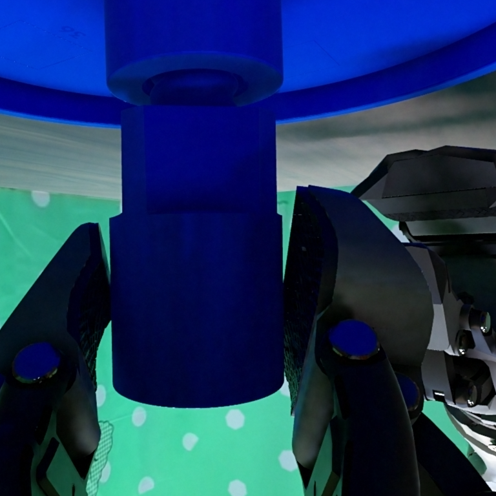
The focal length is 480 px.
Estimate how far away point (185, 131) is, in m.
0.10
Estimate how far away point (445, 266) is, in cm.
17.4
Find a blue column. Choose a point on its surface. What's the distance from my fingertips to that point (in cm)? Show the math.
Where the fingertips would meet: pixel (196, 228), depth ~ 13.1 cm
Blue column: pixel (194, 200), depth ~ 10.4 cm
Ahead = object depth - fingertip depth = 10.4 - 13.1 = -2.7 cm
Right of the fingertips ~ 0.0 cm
Down from the fingertips ~ -0.5 cm
Total distance = sqrt(ahead**2 + right**2 + down**2) = sqrt((-2.7)**2 + 0.0**2 + (-0.5)**2) = 2.7 cm
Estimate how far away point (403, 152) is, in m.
0.19
